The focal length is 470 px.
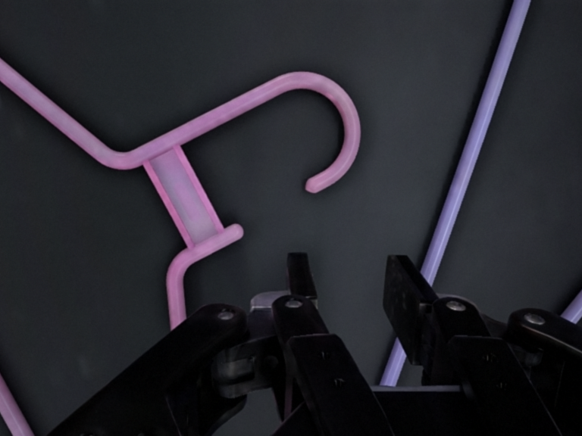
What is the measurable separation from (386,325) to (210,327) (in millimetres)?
133

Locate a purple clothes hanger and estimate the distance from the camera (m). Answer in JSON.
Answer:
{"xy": [433, 259], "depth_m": 0.220}

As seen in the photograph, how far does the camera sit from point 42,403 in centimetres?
20.4

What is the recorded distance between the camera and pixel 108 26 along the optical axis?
19.6cm

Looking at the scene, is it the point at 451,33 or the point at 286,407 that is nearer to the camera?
the point at 286,407

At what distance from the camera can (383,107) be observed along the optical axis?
0.715 feet

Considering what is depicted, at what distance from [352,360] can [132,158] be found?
13.9 cm

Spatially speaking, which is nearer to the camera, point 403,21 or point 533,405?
point 533,405

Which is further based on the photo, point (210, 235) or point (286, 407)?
point (210, 235)

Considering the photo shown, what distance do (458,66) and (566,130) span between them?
0.207 ft

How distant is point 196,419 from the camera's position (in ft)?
0.349

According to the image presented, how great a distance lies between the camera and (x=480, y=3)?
22.1cm

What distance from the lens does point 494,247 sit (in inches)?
9.15

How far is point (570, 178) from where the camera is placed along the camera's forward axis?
0.236 m

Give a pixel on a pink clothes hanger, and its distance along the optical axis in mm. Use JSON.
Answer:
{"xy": [163, 160], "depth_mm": 200}

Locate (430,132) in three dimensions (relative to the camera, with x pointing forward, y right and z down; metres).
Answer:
(0.223, 0.065, -0.040)

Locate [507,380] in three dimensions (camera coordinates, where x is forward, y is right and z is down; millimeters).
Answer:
(92, 42, 31)

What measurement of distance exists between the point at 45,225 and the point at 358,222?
0.139 m

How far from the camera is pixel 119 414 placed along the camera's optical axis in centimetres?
8.4
